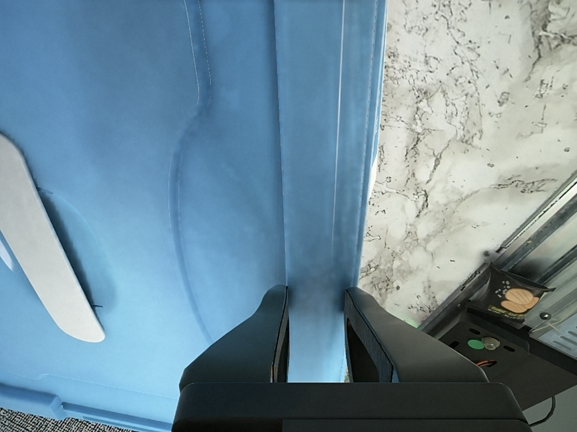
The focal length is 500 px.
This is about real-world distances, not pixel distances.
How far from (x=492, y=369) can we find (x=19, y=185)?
18.47 inches

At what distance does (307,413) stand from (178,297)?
0.384 feet

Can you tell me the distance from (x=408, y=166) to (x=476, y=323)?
0.171 m

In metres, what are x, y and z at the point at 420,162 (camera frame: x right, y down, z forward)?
(0.103, -0.042, 0.391)

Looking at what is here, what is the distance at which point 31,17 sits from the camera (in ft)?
0.423

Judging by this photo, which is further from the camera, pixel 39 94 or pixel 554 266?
pixel 554 266

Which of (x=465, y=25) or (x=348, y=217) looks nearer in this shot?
(x=348, y=217)

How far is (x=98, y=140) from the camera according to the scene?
0.500 feet

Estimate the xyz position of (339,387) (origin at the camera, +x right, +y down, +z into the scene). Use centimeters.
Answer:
(1.0, 3.4, 9.9)

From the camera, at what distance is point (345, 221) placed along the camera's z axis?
15.0cm

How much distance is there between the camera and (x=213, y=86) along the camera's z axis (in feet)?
0.443

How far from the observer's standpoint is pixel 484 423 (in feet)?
0.300

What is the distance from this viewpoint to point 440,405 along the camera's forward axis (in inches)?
3.75

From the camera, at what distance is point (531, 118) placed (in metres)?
0.331

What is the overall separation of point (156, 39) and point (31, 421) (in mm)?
748

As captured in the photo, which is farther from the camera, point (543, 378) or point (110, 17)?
point (543, 378)

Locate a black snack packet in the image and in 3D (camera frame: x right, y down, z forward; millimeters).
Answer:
(505,300), at (184, 72, 421)

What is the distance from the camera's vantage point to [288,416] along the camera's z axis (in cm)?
9.3
